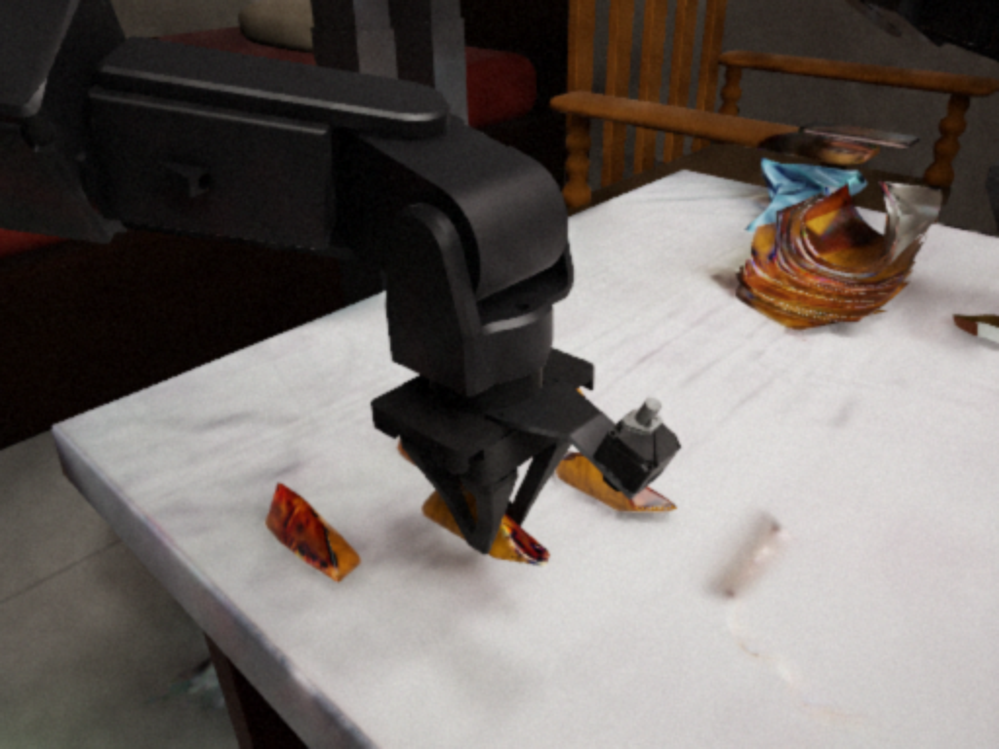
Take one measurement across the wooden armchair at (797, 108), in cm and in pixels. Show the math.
True size ~ 80.7 cm
Endpoints: (552, 108), (967, 108)
Apparent size = 967 - 552 = 415 px
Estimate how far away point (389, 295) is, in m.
0.356
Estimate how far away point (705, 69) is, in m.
1.765
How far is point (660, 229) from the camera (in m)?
0.952
